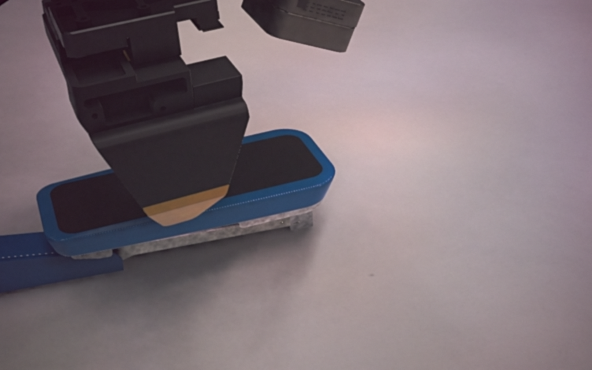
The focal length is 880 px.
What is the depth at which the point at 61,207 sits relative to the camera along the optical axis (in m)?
0.40

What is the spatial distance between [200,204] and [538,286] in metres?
0.16

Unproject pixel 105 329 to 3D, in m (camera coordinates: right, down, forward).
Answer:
(-0.083, 0.063, 0.380)

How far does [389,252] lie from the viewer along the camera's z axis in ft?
1.41

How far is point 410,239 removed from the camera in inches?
17.27

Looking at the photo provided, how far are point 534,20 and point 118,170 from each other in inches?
17.95

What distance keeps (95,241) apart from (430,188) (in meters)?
0.19

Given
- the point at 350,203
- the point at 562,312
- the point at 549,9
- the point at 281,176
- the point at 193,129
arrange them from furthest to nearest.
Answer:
the point at 549,9 → the point at 350,203 → the point at 281,176 → the point at 562,312 → the point at 193,129

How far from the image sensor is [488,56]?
2.072 ft

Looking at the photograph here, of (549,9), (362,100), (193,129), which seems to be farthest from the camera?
(549,9)

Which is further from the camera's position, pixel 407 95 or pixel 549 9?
pixel 549 9

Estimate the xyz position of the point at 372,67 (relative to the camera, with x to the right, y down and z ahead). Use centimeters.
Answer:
(5.3, -8.2, 61.4)

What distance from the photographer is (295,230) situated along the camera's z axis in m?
0.45

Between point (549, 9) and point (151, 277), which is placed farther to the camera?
point (549, 9)

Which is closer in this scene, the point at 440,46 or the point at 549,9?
the point at 440,46

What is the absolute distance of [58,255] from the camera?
0.40 m

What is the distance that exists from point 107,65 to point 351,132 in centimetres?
22.8

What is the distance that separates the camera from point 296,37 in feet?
1.22

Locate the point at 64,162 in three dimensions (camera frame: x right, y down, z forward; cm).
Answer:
(-13.2, -1.3, 50.0)

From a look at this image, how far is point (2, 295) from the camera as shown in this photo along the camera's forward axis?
0.40 m

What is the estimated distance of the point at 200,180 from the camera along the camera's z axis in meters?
0.34

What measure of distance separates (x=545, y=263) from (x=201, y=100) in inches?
7.55

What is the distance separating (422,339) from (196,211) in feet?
0.36
